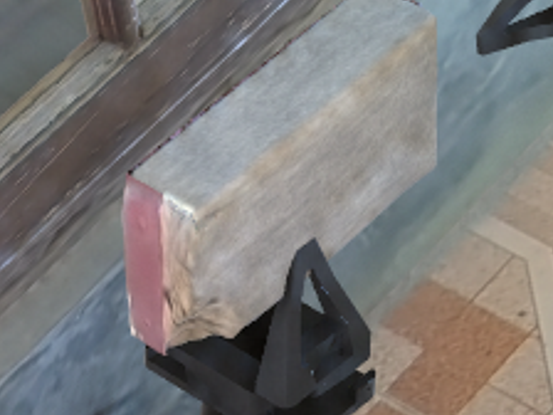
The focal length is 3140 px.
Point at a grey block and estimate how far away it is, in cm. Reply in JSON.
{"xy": [220, 228], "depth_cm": 142.8}
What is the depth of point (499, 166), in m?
2.118
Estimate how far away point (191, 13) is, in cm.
179.9
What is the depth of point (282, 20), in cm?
188.5
